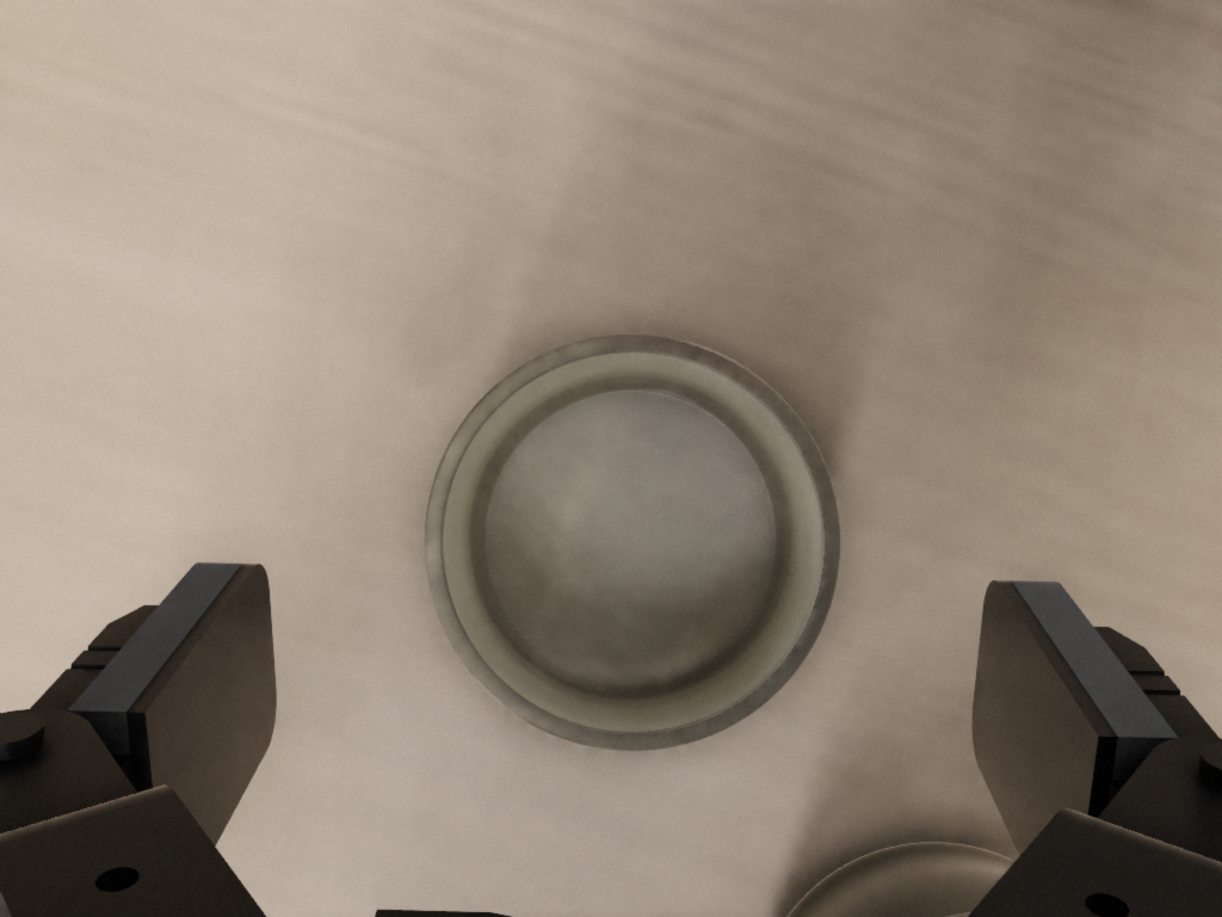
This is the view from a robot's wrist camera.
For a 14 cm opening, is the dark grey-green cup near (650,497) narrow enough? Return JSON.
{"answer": true}
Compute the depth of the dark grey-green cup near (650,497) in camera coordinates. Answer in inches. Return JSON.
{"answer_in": 8}
